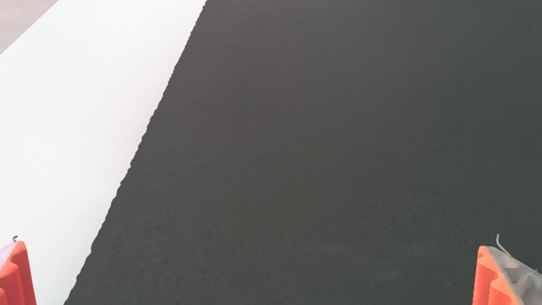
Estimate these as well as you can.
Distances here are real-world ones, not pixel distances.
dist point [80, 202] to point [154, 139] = 9.7 centimeters.
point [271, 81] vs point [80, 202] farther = Point [271, 81].
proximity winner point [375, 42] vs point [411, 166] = Point [411, 166].
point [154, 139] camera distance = 60.7 centimeters.
